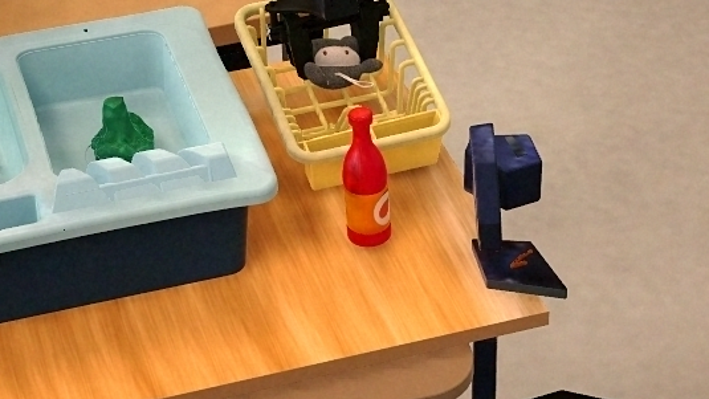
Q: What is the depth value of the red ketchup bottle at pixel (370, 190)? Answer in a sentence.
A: I'd estimate 1.37 m.
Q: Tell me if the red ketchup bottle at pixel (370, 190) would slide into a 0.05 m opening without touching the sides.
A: yes
